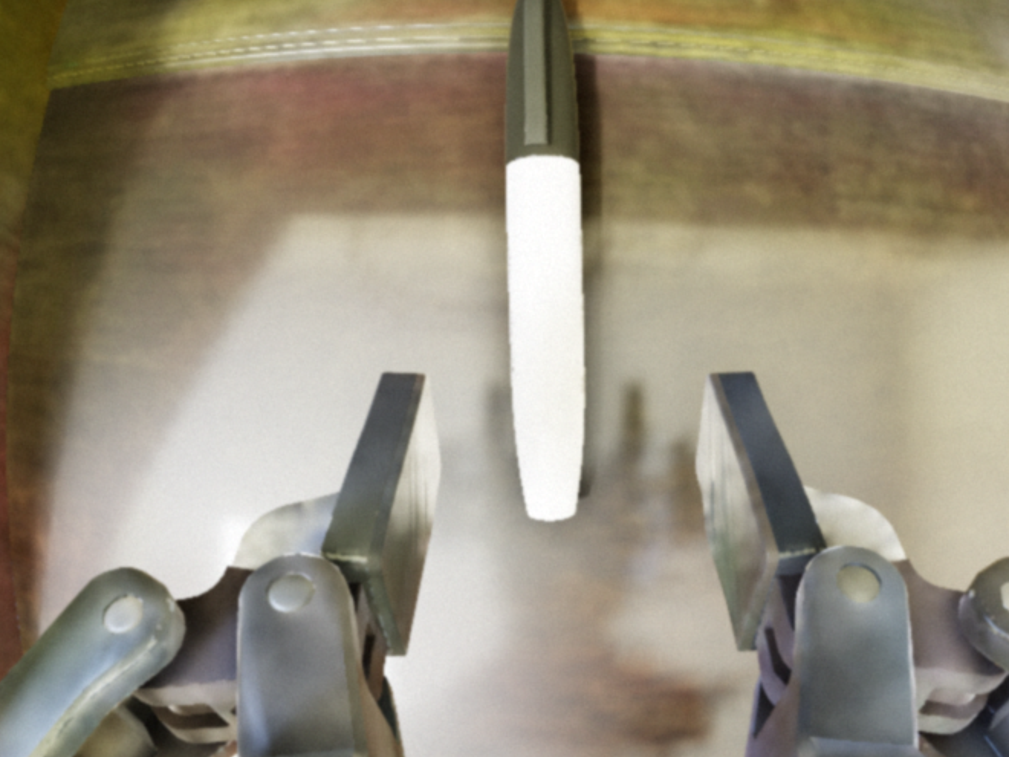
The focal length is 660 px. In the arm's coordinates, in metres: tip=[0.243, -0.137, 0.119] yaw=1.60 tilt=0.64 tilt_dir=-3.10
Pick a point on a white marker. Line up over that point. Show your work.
White marker: pixel (554, 415)
Where the gripper would land: (565, 404)
Error right in the image ≈ -0.003 m
Error up in the image ≈ -0.002 m
Image right, in the arm's axes = (cos(yaw), sin(yaw)) = (cos(1.60), sin(1.60)) = (-0.029, 1.000)
Image up, in the arm's axes = (-sin(yaw), cos(yaw)) = (-1.000, -0.029)
Move = error right * image right + error up * image up = -0.003 * (-0.029, 1.000) + (-0.002) * (-1.000, -0.029) = (0.002, -0.003) m
Target = tip + move = (0.243, -0.137) + (0.002, -0.003) = (0.245, -0.140) m
Length of the move = sqrt(0.002^2 + (-0.003)^2) = 0.004 m
Lined up already (within 0.02 m)? 0.004 < 0.02, so yes
